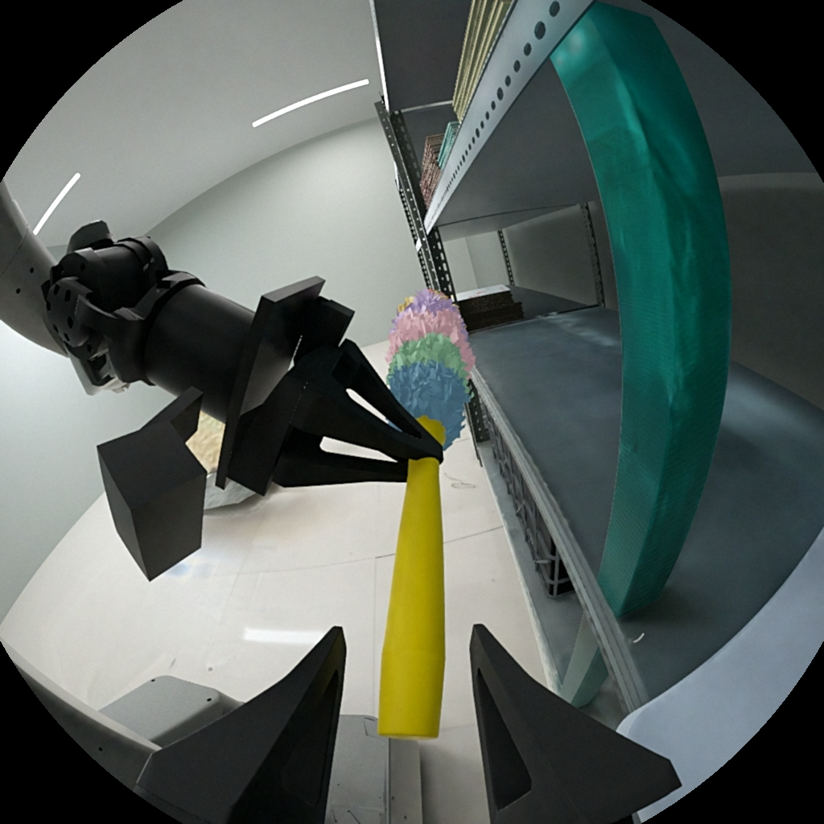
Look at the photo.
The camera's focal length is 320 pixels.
Aligning the claw with pixel x=319, y=327 in the tool frame takes 43 millimeters left and 100 millimeters up.
In the left-right direction, pixel x=393, y=591 is displaced from the claw by 4 millimeters left.
The gripper's remaining advance to be level with pixel x=647, y=510 is 68 millimeters.
On the wrist cam picture, pixel x=393, y=591 is away from where the fingers aim, vertically, by 16 millimeters up.
Depth-wise, along the approach, pixel x=319, y=327 lies in front of the fingers by 83 millimeters.
In the left-right direction, pixel x=647, y=510 is displaced from the claw by 145 millimeters right.
